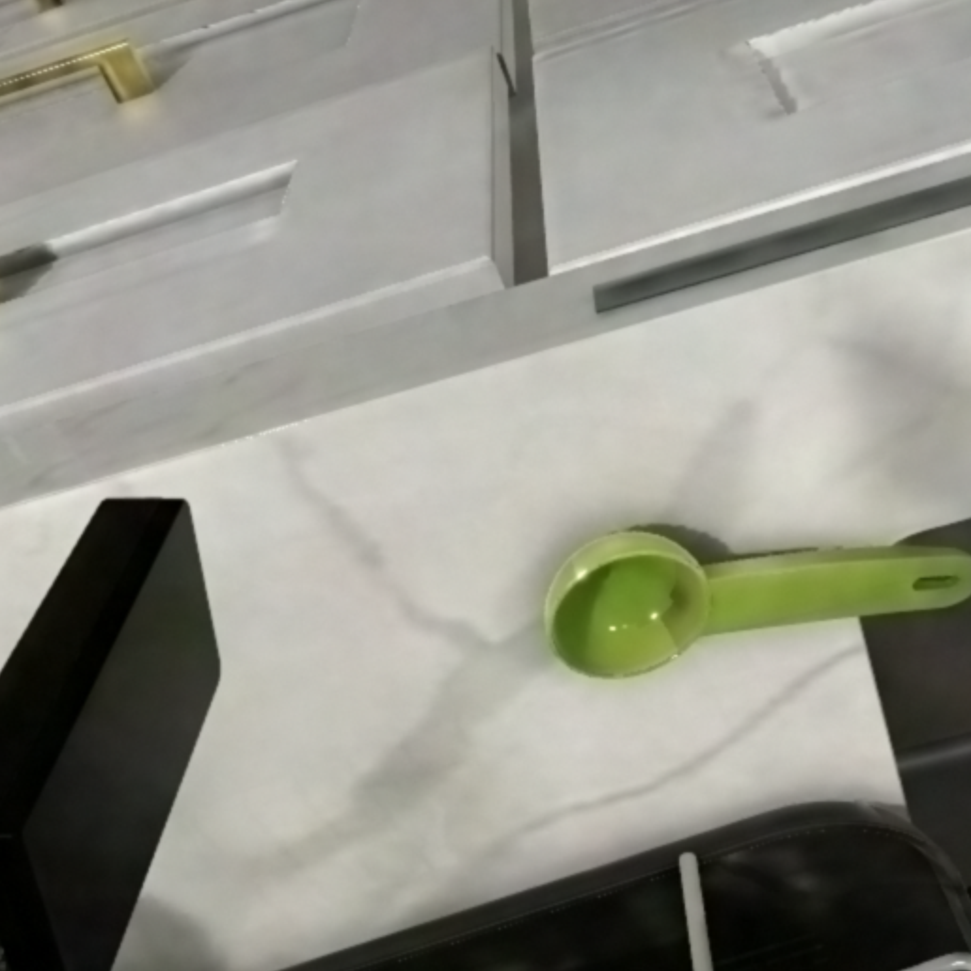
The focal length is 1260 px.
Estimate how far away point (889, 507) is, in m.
0.322
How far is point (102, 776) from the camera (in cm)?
9.1
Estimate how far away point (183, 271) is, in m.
0.404
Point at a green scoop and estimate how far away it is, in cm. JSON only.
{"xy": [650, 599], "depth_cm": 32.9}
